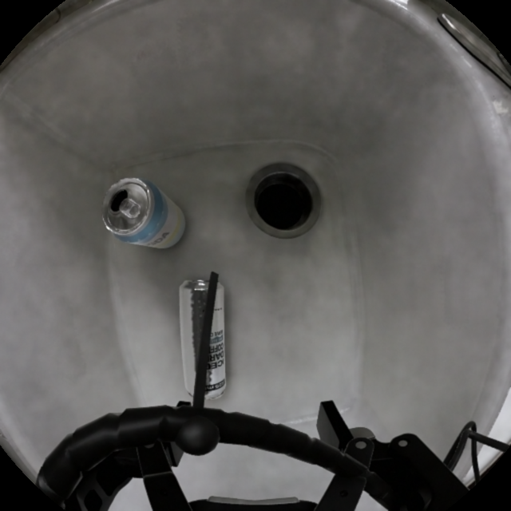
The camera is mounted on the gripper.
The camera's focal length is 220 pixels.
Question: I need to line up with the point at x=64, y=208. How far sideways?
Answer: Left by 9.2 inches

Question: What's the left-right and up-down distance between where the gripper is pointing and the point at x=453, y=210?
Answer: Right by 6.3 inches; up by 5.2 inches

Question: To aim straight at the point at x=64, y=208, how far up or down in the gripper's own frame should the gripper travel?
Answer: Up by 6.1 inches

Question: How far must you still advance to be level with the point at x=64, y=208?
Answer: 2.9 inches

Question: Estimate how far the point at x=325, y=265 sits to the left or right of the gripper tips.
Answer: Right by 4.0 inches

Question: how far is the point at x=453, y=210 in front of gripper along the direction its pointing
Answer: 0.2 inches

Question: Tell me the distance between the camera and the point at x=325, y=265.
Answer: 12.0 inches

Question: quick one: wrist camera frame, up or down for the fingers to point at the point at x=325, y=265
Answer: Up

